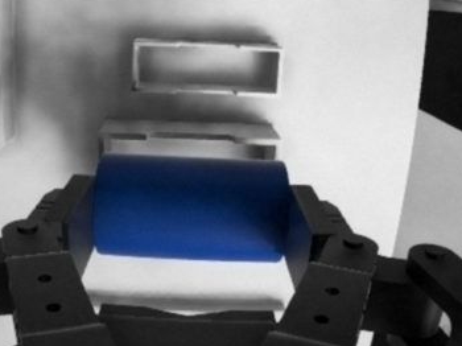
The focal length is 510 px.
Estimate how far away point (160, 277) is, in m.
0.21
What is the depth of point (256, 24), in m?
0.19
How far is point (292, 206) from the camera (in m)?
0.14
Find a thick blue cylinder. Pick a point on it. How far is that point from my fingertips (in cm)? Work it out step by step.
Where the fingertips would meet: at (191, 213), depth ≈ 15.2 cm
Thick blue cylinder: at (231, 226), depth ≈ 14.5 cm
Ahead = object depth - fingertip depth = 14.5 - 15.2 = -0.7 cm
Right of the fingertips ≈ 1.2 cm
Down from the fingertips ≈ 0.3 cm
Distance = √(ahead² + right² + down²) = √((-0.7)² + 1.2² + 0.3²) = 1.4 cm
